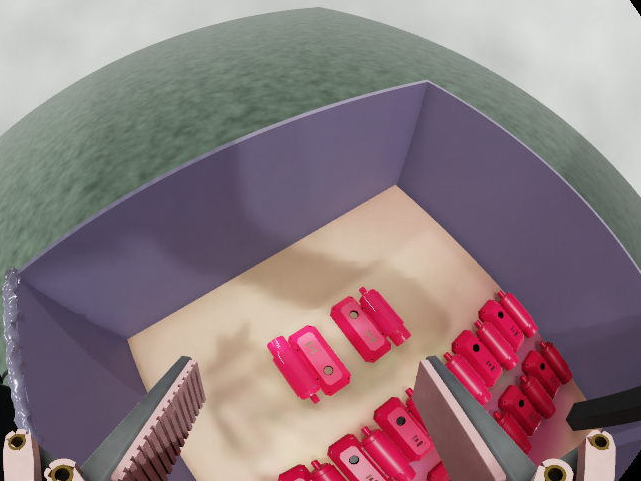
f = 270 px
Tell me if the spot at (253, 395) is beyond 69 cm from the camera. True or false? false
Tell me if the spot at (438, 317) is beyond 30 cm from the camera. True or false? true
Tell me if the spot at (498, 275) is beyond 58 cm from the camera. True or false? false
